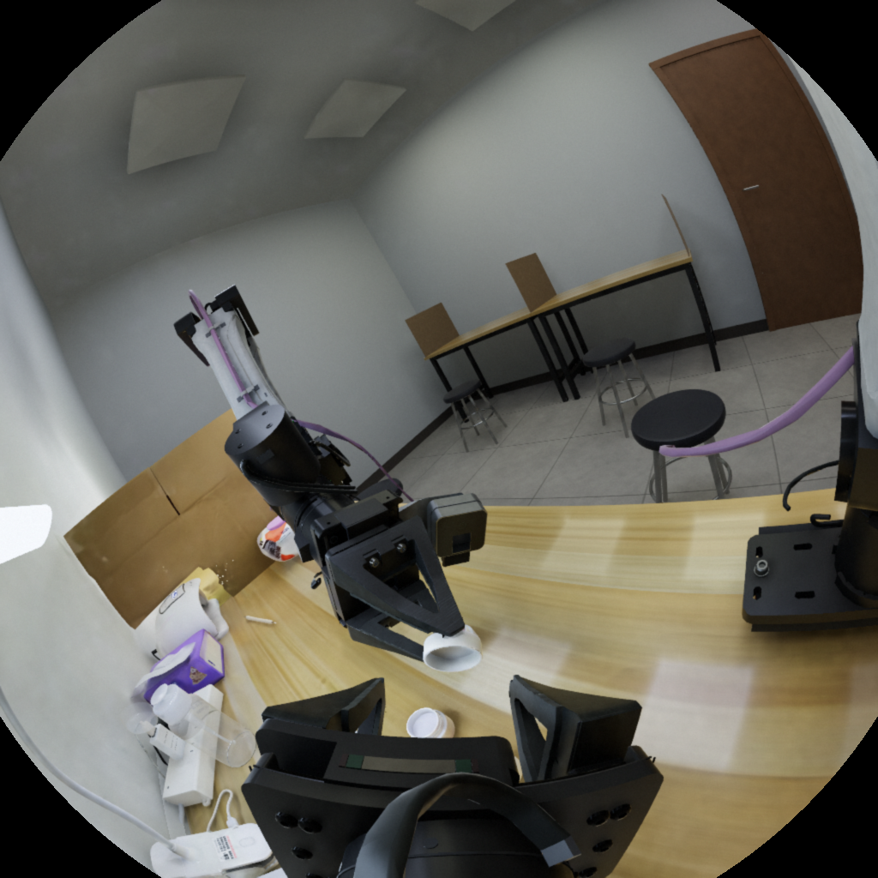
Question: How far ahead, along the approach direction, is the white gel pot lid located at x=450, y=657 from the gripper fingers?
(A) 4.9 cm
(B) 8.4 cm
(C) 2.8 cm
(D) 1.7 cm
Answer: (A) 4.9 cm

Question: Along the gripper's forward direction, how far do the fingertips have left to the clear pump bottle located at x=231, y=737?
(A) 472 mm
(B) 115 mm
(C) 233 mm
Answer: (B) 115 mm

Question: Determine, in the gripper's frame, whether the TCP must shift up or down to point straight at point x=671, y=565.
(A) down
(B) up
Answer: (B) up

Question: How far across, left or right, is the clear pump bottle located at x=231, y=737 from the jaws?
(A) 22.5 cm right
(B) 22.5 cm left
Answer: (B) 22.5 cm left

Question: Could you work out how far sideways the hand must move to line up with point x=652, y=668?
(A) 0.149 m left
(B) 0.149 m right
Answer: (B) 0.149 m right

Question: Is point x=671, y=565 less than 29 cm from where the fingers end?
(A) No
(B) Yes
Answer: (B) Yes

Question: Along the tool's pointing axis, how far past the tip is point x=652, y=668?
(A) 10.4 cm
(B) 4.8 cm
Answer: (B) 4.8 cm

